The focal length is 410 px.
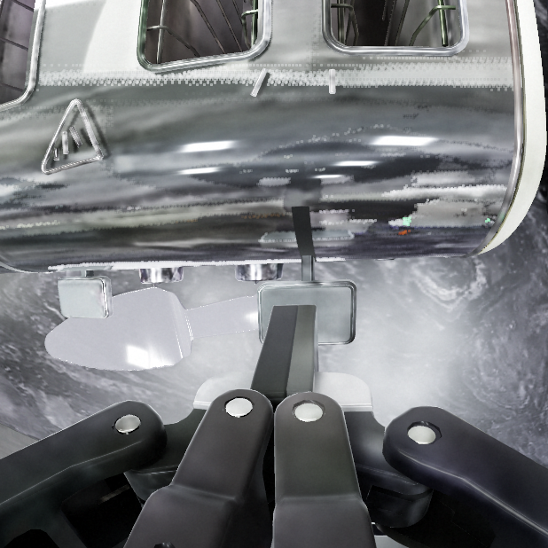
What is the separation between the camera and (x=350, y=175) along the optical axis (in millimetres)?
99

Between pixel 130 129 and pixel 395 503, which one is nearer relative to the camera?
pixel 395 503

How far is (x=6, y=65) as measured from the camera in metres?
0.126

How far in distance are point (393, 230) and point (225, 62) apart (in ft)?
0.211

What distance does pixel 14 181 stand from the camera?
0.364 feet

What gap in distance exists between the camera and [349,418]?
0.234 feet

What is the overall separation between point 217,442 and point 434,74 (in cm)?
9.2

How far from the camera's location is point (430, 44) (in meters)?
0.116

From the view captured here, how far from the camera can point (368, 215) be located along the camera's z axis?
0.353 ft

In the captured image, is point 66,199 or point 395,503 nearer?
point 395,503

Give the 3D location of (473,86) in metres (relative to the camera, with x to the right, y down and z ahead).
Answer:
(0.047, -0.046, 0.085)

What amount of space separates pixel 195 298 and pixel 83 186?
18.0 centimetres

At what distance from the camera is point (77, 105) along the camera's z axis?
0.099m

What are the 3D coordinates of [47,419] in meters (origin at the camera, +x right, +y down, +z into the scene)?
(-0.208, 0.128, 0.321)

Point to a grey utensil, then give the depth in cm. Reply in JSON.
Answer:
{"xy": [160, 332], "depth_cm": 28.8}

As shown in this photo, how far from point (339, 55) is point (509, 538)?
0.338 ft

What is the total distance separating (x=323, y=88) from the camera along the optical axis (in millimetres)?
92

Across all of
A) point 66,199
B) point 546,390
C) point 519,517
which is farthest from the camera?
point 546,390
